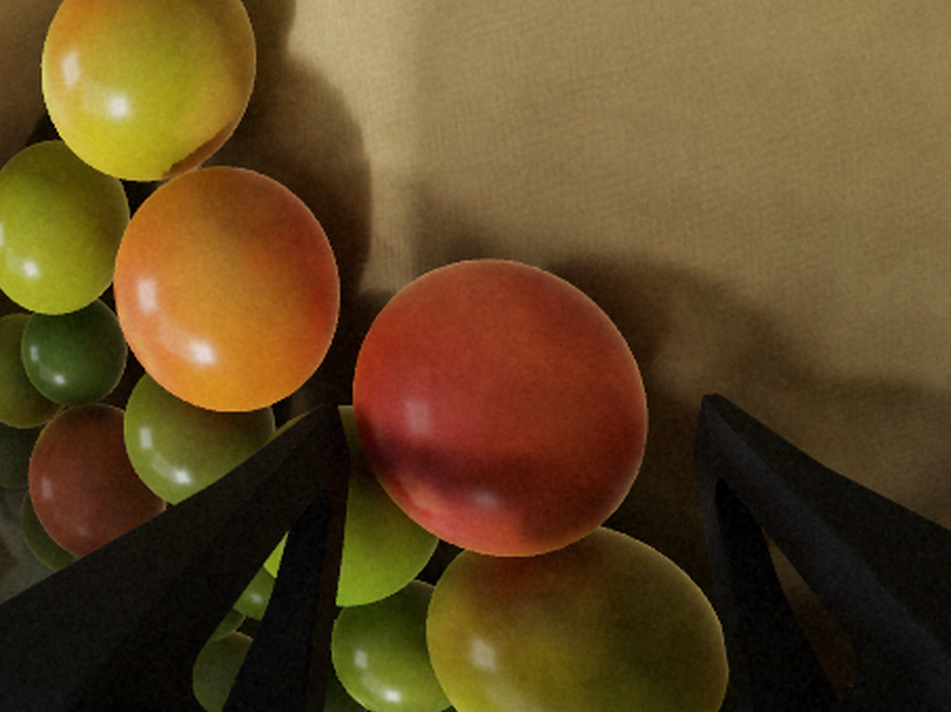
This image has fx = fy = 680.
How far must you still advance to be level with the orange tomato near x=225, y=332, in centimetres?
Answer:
0.6 cm
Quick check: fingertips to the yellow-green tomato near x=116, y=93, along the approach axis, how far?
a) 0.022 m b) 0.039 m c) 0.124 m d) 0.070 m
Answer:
a
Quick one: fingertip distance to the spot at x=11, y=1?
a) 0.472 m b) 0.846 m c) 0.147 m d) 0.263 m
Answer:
c
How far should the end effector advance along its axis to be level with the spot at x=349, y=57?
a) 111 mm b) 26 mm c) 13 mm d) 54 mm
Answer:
d
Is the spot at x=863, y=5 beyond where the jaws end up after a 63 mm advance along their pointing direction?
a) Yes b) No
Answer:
b
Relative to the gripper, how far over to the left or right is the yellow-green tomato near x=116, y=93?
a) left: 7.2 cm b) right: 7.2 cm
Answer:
a
